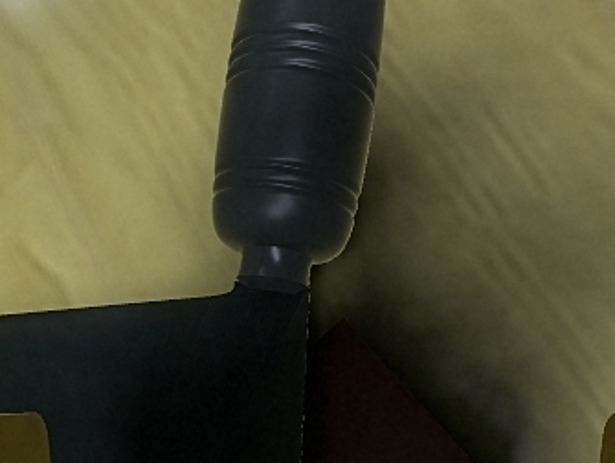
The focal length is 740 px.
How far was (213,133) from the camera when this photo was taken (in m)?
0.21

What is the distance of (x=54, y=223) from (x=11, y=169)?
2.1cm

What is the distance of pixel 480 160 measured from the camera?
0.21 meters

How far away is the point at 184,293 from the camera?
0.20m

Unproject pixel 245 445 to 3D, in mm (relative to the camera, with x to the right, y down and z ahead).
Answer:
(-15, 51, 171)

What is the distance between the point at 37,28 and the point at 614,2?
16.7 centimetres

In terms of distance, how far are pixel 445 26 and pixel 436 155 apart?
0.126 ft

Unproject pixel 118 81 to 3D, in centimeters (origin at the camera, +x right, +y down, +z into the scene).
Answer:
(-5.5, -4.3, 22.0)

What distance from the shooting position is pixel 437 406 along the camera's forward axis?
0.19 meters

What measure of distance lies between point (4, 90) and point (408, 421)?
15.0 centimetres

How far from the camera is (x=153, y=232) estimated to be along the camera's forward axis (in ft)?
0.68

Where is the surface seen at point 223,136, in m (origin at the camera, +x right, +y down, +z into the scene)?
(-0.020, -0.022, 0.181)

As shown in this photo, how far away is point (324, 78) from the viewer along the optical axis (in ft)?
0.57

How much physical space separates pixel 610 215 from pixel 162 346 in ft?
0.40

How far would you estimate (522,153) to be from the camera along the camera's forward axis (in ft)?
0.68

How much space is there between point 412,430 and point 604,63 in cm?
11.6

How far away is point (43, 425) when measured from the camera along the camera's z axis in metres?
0.09

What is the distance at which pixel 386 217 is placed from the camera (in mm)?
204
